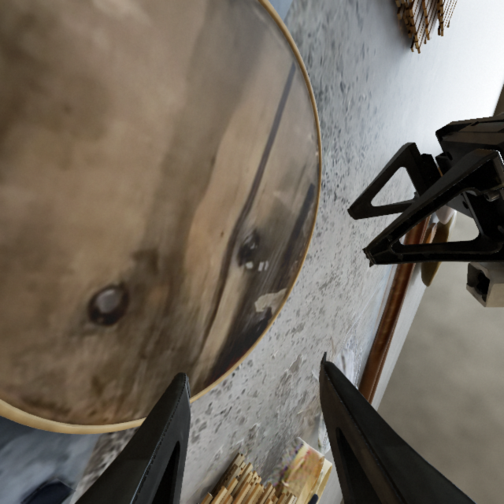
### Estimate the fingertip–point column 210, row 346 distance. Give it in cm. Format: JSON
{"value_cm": 14.5}

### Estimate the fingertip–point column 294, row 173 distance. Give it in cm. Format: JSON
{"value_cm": 20.3}

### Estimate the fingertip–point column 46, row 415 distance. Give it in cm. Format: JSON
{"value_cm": 12.4}

